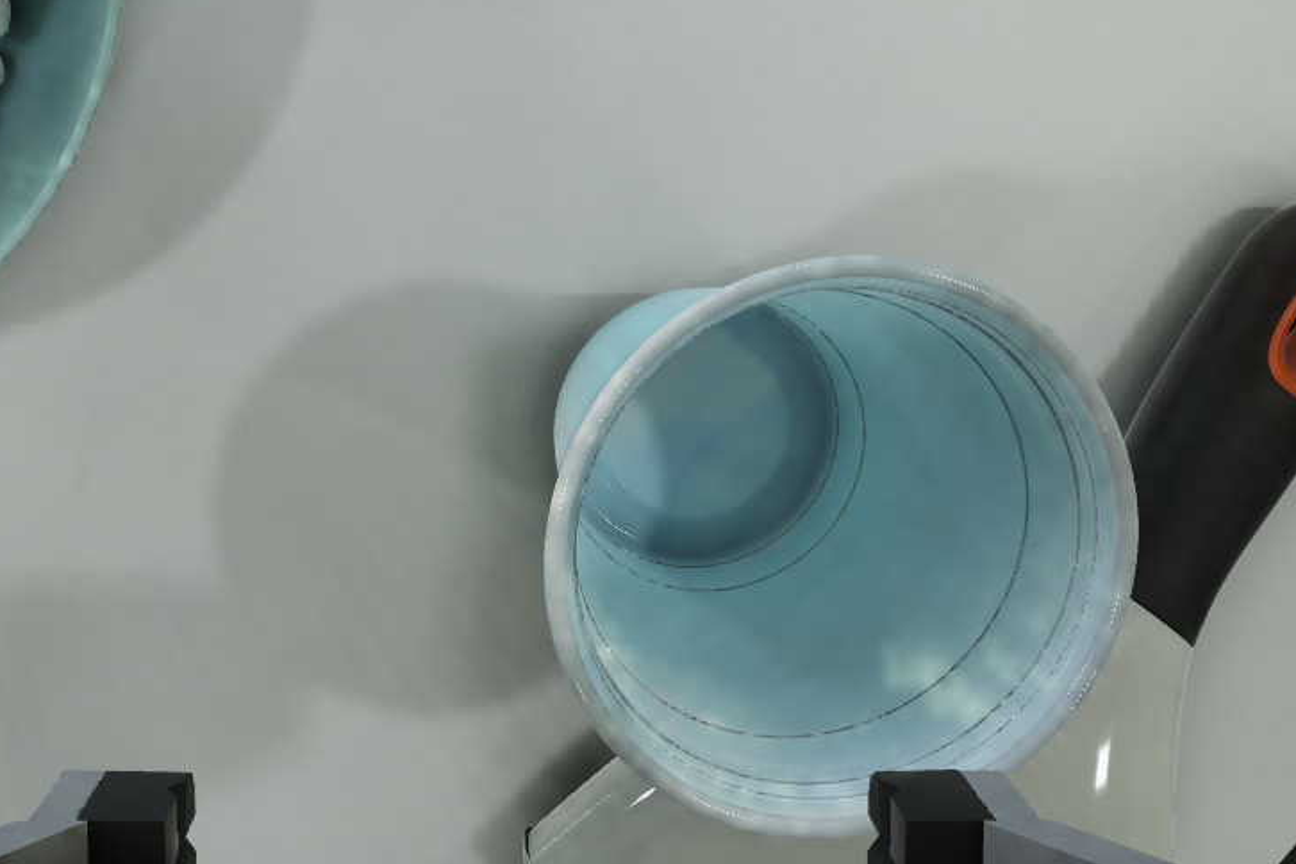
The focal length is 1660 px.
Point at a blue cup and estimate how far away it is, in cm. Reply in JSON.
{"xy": [734, 543], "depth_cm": 37.8}
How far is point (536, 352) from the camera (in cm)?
37.3
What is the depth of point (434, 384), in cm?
37.2
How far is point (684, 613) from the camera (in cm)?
34.3
